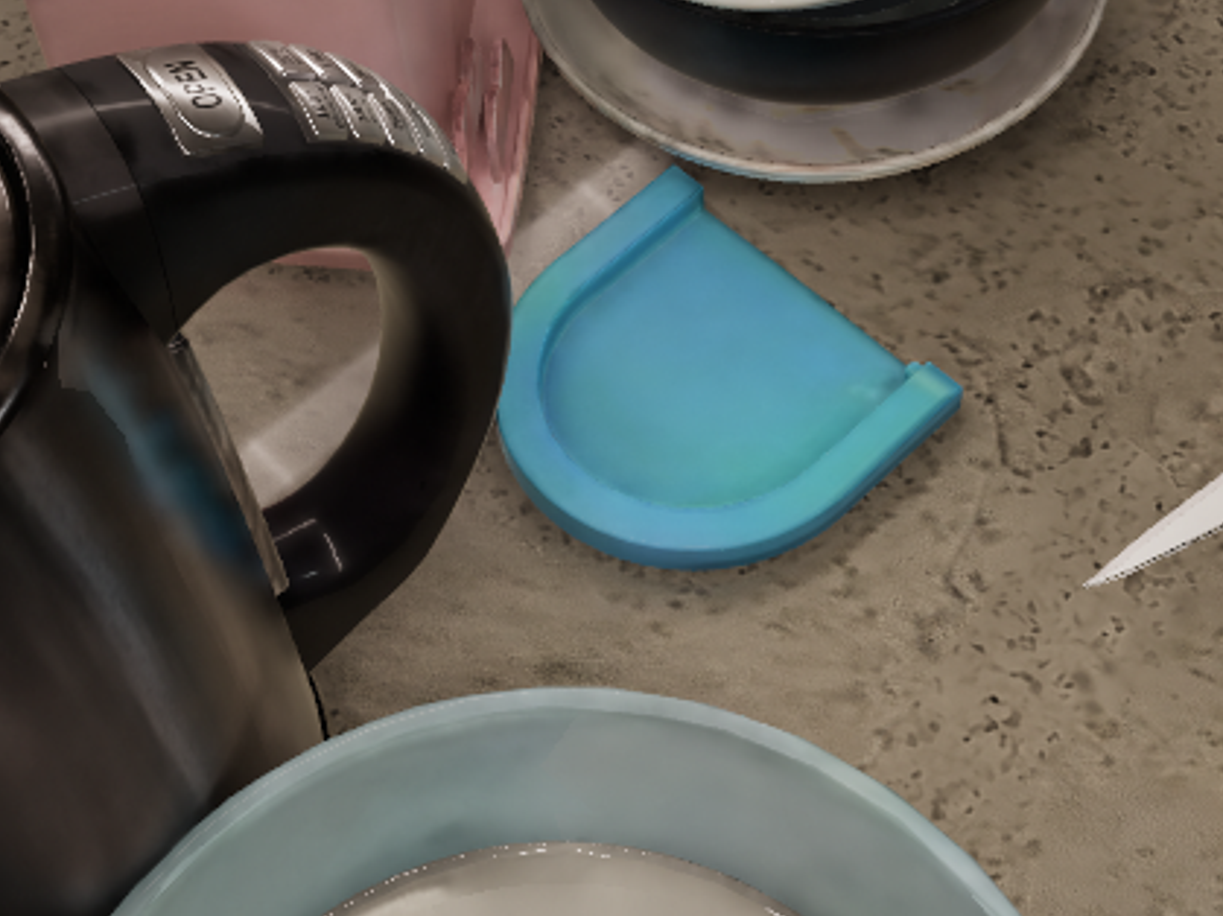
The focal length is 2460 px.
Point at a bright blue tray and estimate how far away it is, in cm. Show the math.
Position in the image: (751, 415)
Opposite edges: (532, 280), (840, 518)
Size in pixels = sqrt((840 - 532)^2 + (518 - 280)^2) = 389 px
Actual size ≈ 11.1 cm
Depth = focal length * actual size / size in pixels = 2460 * 11.1 / 389 = 70.2 cm
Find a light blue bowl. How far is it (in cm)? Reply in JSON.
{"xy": [550, 786], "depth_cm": 53.8}
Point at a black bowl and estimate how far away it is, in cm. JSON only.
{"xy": [938, 53], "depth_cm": 66.9}
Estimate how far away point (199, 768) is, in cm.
50.2
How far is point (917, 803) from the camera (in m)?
0.607
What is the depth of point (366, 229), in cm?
48.5
